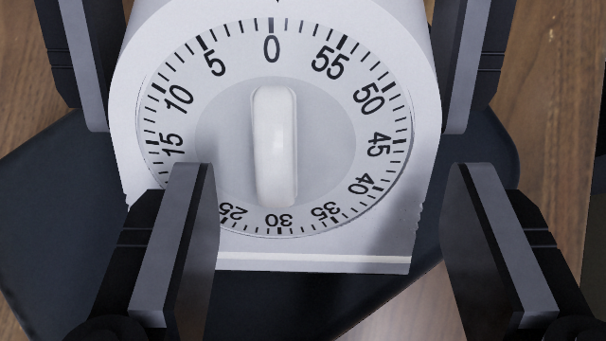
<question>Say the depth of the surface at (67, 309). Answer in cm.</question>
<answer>23.9 centimeters</answer>
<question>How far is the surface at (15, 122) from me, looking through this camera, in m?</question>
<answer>0.327 meters</answer>
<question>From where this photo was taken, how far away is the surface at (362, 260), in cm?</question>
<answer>15.6 centimeters</answer>
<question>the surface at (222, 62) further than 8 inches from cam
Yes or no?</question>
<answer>no</answer>
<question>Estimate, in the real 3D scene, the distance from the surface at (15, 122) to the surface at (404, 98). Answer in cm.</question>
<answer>28.0 centimeters</answer>
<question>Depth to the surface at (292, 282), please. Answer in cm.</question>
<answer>24.2 centimeters</answer>
